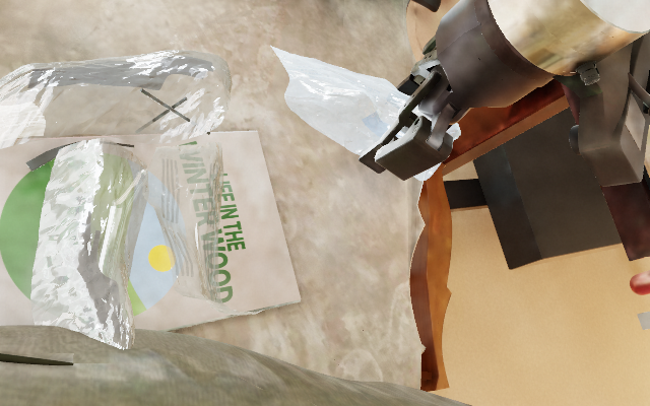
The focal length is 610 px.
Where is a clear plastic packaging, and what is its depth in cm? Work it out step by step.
Position in the image: (154, 102)
Opposite edges: (114, 56), (117, 137)
Span in pixels = √((117 − 114)² + (137 − 56)²) = 81 px
Real span ≈ 5.7 cm
Depth = focal length × real span ÷ span in pixels = 610 × 5.7 ÷ 81 = 42.9 cm
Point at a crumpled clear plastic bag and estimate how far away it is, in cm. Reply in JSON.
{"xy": [88, 266], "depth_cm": 36.8}
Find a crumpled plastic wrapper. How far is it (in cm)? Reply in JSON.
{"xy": [353, 111], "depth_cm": 47.3}
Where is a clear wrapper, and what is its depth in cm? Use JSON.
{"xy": [188, 213], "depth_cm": 42.2}
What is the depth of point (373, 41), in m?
0.657
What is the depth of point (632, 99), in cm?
36.3
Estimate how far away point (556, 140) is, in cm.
137.4
